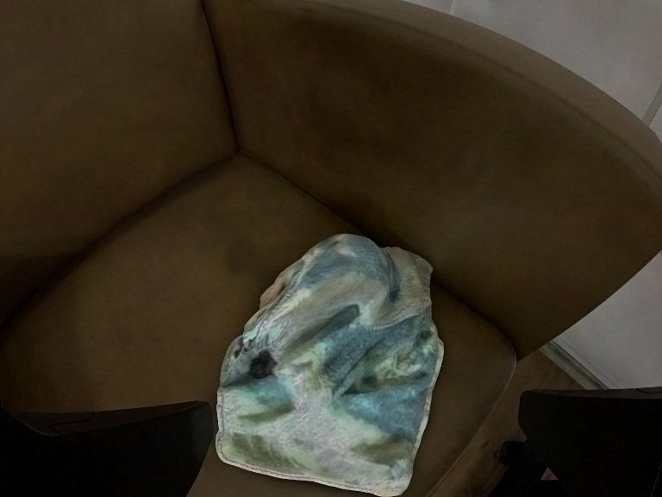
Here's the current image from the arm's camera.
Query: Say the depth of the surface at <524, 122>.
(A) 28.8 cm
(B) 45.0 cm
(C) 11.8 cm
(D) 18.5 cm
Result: D
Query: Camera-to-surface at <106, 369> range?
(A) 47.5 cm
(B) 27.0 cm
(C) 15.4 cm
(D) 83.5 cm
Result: B
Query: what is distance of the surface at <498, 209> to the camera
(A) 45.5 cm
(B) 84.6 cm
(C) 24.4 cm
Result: C
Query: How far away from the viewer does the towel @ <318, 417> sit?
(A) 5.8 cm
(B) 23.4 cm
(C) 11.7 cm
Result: B
